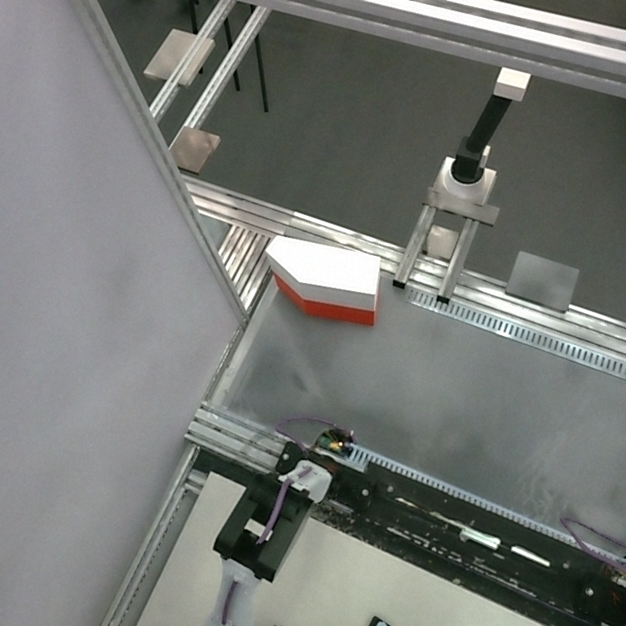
Which sits further from the lens, point <274, 279> or point <94, 562>? Point <274, 279>
I'd like to know the distance between point <274, 279> and point <522, 412>. [m] 0.622 m
Along the viewing direction, how far away is point <198, 222>? [m] 0.987 m
Hey, which is nearer the camera, point <182, 342> or point <15, 24>? Point <15, 24>
Is point <588, 332> in excess of 0.8 m from the lens? Yes
Check whether the distance from the camera to point <522, 412> is below 3 m. Yes
